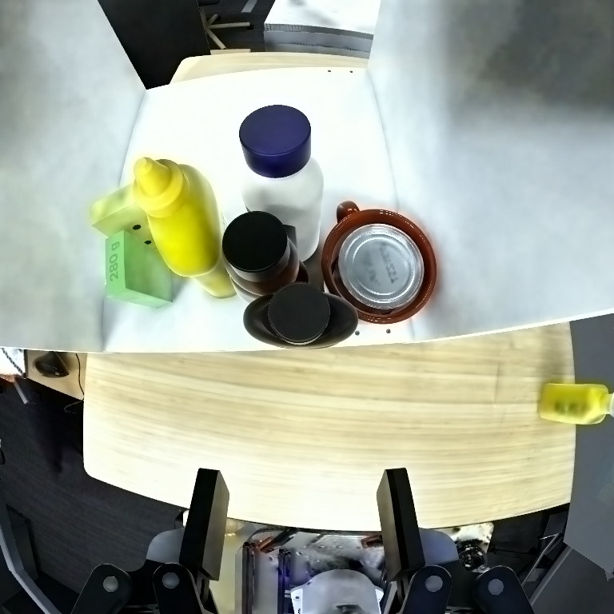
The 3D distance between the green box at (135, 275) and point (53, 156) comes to 15.1 centimetres.
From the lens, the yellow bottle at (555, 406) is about 29.7 centimetres away.
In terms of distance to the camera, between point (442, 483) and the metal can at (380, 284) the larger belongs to point (442, 483).
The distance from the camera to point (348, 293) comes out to 24.0 centimetres.
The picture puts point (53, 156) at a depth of 20.5 centimetres.
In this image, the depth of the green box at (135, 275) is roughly 23.4 centimetres.
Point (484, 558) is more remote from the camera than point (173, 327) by 14.9 centimetres.
